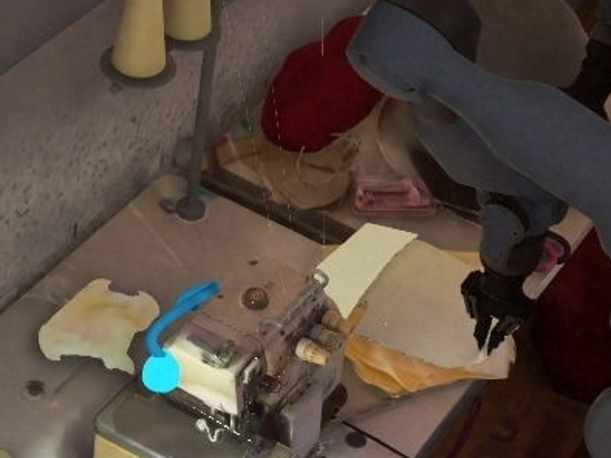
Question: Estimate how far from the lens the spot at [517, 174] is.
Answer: 1.97 meters

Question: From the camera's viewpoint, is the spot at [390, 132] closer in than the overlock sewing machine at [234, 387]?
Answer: No

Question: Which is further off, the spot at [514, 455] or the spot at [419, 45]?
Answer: The spot at [514, 455]

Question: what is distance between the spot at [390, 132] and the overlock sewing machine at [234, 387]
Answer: 0.73 meters

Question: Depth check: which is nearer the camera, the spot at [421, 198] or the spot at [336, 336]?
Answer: The spot at [336, 336]

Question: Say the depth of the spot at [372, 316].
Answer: 2.40 meters

